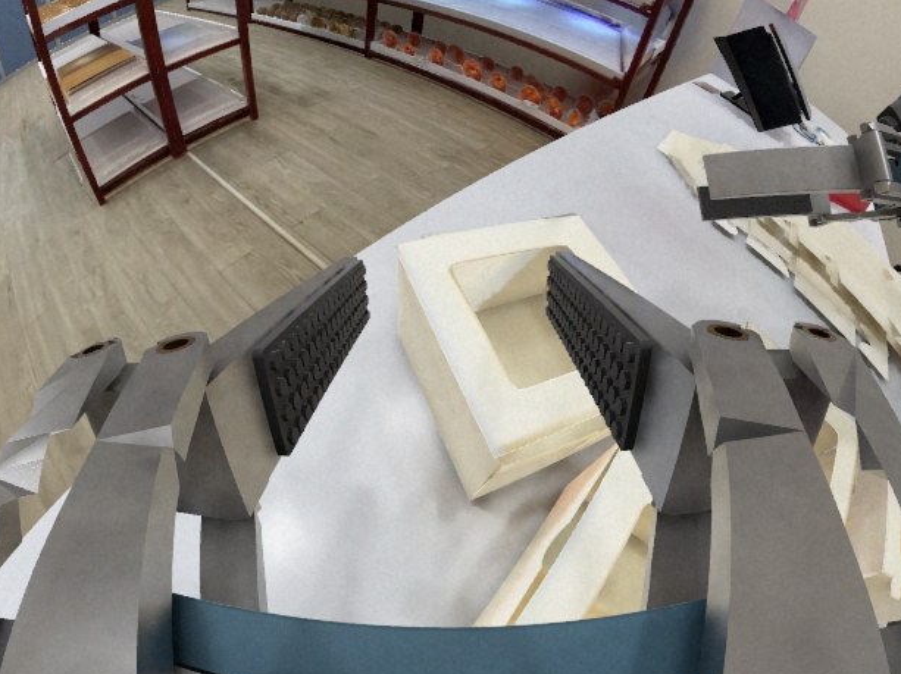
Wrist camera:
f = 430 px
Query: how far to the surface at (573, 191) from gripper tips in each direction
Round it.
Result: right 5 in, up 1 in and forward 14 in
Query: Please tell me the depth of the surface at (335, 466) as seen from the camera. Round it.
Result: about 10 in
Query: The surface at (335, 466) right of the gripper? (yes/no)
Result: no
Query: How far to the side of the end effector does the surface at (620, 248) lie? Round it.
Result: right 6 in
Query: What distance along the pointing axis separates the jaws from the surface at (620, 248)? Round it.
Result: about 11 in
